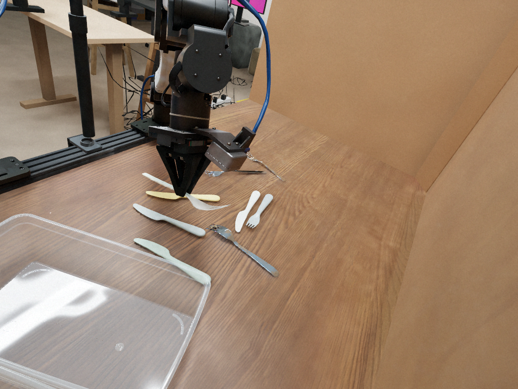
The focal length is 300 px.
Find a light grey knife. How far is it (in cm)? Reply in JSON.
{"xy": [156, 216], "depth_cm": 64.0}
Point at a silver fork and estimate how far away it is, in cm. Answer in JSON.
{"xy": [222, 230], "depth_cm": 64.0}
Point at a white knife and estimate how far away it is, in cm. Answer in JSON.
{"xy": [242, 219], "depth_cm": 69.9}
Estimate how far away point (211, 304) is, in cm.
51.5
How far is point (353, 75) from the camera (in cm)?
111.8
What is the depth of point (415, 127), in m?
1.08
